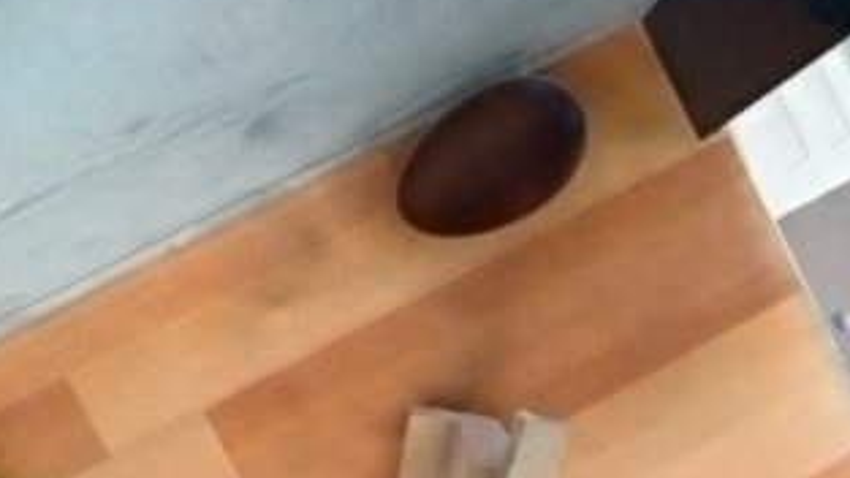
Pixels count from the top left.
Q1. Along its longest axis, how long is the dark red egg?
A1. 5.7 centimeters

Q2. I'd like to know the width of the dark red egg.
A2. 3.8 centimeters

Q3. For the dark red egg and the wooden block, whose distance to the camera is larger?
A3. the wooden block

